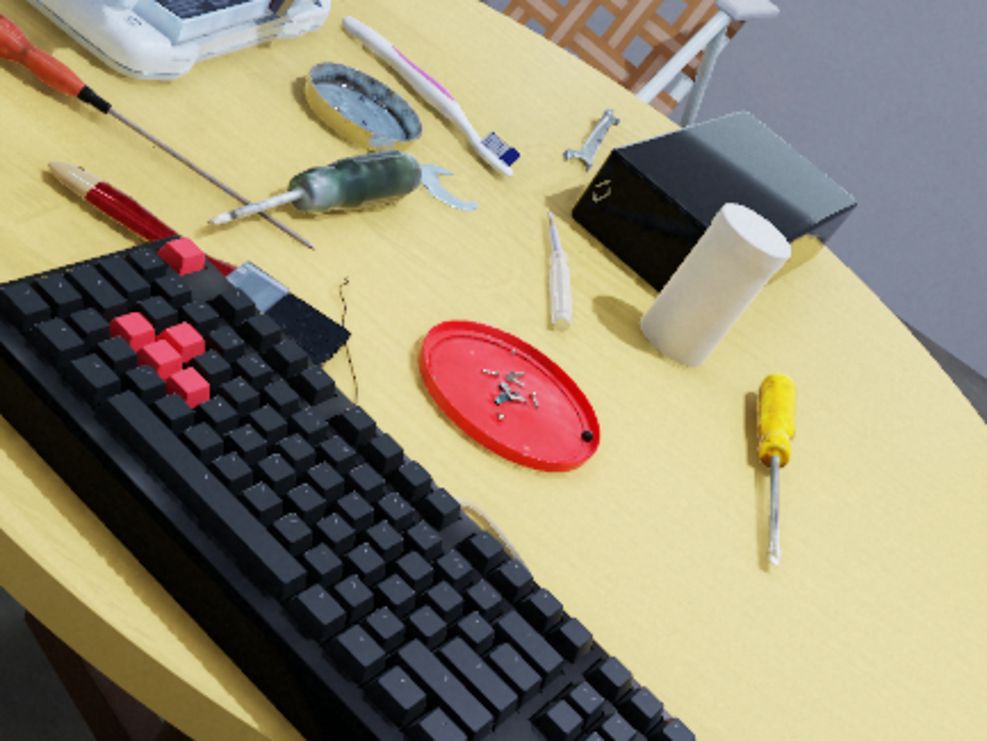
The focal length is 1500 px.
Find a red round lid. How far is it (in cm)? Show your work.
Location: (559, 436)
Edges: (426, 335), (590, 458)
Span in pixels = sqrt((590 - 426)^2 + (458 - 335)^2) = 205 px
Real span ≈ 12.1 cm
Depth = focal length * real span / span in pixels = 1500 * 12.1 / 205 = 88.5 cm
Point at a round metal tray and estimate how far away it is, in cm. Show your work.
Location: (331, 90)
Edges: (310, 77), (416, 141)
Span in pixels = sqrt((416 - 310)^2 + (141 - 77)^2) = 124 px
Real span ≈ 8.7 cm
Depth = focal length * real span / span in pixels = 1500 * 8.7 / 124 = 105.2 cm
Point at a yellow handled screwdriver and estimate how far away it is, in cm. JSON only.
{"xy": [771, 427], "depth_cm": 99.2}
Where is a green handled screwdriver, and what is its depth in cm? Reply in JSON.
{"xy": [377, 178], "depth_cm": 94.1}
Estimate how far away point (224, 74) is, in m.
1.000
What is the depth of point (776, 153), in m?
1.283
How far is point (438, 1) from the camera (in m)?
1.321
